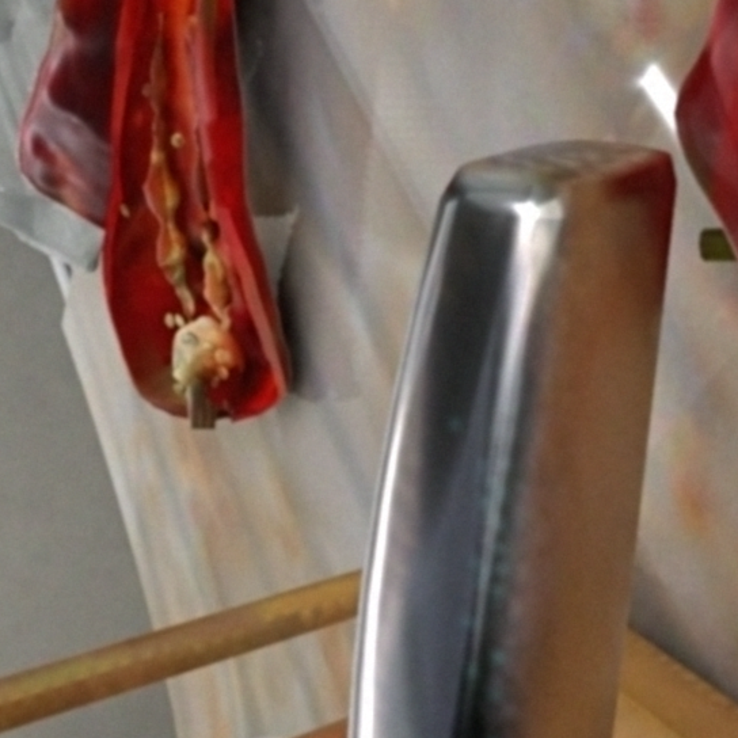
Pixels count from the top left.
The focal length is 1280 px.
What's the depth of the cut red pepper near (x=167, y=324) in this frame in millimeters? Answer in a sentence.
The range from the camera to the cut red pepper near (x=167, y=324) is 365 mm.
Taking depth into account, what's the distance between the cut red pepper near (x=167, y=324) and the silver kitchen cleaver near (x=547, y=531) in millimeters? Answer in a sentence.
Measured point to point, the cut red pepper near (x=167, y=324) and the silver kitchen cleaver near (x=547, y=531) are 270 mm apart.
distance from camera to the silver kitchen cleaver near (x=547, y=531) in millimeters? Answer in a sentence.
The silver kitchen cleaver near (x=547, y=531) is at a depth of 106 mm.
